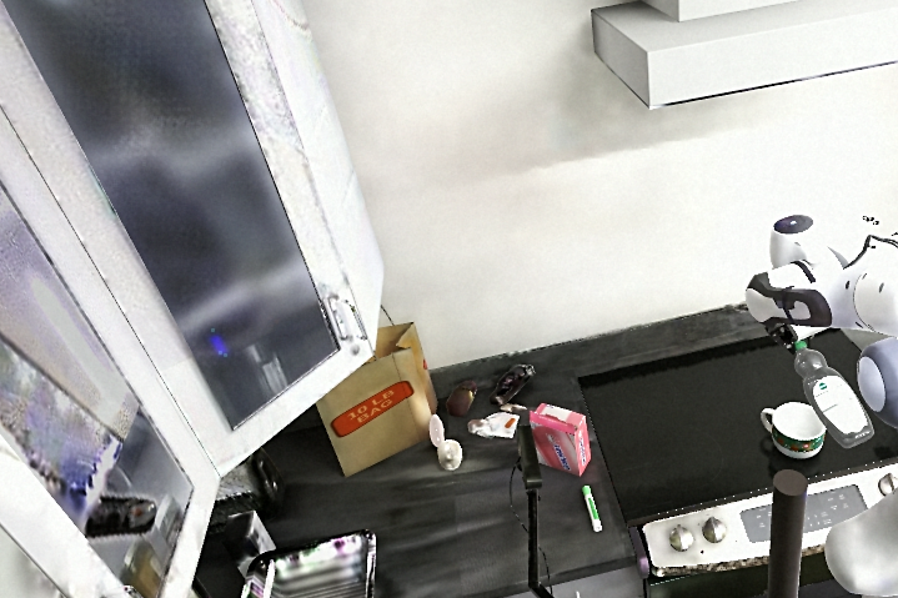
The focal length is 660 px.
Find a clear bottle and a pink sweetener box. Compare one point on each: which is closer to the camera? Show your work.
Clear bottle: at (827, 401), depth ≈ 134.3 cm
Pink sweetener box: at (563, 431), depth ≈ 156.8 cm
Compare the depths: 134.3 < 156.8
Closer: clear bottle
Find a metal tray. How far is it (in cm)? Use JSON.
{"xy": [327, 588], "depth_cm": 146.7}
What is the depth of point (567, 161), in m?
1.644
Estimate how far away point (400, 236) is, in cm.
166.8
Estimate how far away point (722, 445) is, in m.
1.656
